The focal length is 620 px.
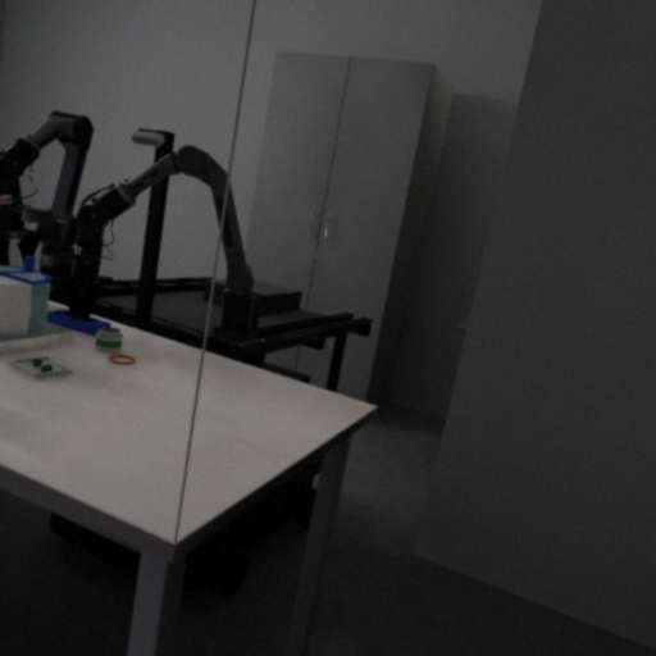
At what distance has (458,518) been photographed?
2.079 meters

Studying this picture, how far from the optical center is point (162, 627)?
0.726m

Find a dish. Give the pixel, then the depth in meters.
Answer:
[27,365], 1.097 meters

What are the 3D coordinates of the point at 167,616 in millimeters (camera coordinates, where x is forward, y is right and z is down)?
(731, -191, 343)

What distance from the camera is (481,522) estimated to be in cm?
204.9

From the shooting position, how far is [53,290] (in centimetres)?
164.2

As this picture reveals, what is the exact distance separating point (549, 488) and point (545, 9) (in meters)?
1.452

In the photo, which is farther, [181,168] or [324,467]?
[181,168]

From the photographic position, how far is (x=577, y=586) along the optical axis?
194.6cm

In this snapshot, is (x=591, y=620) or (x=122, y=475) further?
(x=591, y=620)

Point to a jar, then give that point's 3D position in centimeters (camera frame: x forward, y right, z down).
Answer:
(106, 344), at (126.3, -45.3, 3.3)

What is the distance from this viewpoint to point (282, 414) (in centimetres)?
110.0

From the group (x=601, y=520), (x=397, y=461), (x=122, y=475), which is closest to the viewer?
(x=122, y=475)

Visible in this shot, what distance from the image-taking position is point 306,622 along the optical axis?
129.3cm

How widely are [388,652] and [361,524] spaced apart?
0.665 metres

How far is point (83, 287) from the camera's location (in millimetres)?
1420

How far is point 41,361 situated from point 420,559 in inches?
59.83

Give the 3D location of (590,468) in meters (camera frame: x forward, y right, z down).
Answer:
(1.894, 0.805, 0.431)

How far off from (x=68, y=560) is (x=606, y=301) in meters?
1.747
